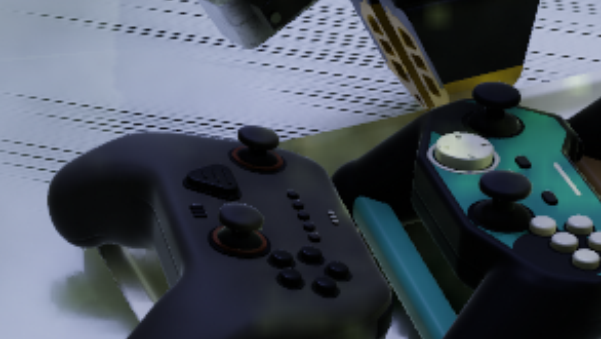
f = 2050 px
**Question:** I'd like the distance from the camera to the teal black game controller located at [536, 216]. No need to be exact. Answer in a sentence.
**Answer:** Looking through the camera, the teal black game controller located at [536, 216] is about 0.71 metres away.

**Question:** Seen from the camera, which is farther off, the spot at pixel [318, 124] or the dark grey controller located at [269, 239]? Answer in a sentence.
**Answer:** Between the spot at pixel [318, 124] and the dark grey controller located at [269, 239], the object deeper in the scene is the spot at pixel [318, 124].

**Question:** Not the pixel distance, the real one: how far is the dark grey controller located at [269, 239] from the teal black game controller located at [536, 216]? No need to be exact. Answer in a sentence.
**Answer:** From the dark grey controller located at [269, 239] to the teal black game controller located at [536, 216] it is 0.09 metres.

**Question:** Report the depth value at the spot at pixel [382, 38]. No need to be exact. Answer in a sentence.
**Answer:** The spot at pixel [382, 38] sits 0.86 metres from the camera.

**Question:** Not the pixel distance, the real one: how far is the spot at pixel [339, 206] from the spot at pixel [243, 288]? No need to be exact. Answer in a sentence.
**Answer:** The direct distance between the spot at pixel [339, 206] and the spot at pixel [243, 288] works out to 0.08 metres.

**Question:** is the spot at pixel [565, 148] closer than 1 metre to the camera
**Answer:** Yes.

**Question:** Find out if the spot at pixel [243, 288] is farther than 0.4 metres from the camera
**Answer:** Yes.

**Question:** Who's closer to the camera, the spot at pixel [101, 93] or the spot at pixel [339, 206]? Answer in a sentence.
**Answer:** Of the spot at pixel [101, 93] and the spot at pixel [339, 206], the lower depth value goes to the spot at pixel [339, 206].

